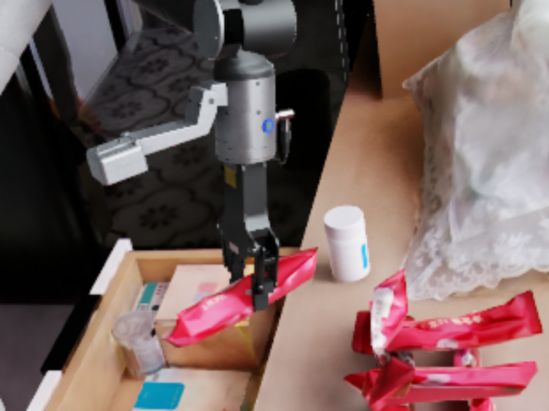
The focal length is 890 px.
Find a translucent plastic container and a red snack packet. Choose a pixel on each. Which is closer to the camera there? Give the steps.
Translucent plastic container: at (147, 357), depth ≈ 120.4 cm
Red snack packet: at (212, 307), depth ≈ 88.6 cm
Compare the depths: 88.6 < 120.4
Closer: red snack packet
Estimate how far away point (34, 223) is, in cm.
268.4
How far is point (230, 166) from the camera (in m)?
0.850
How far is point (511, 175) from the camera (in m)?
1.009
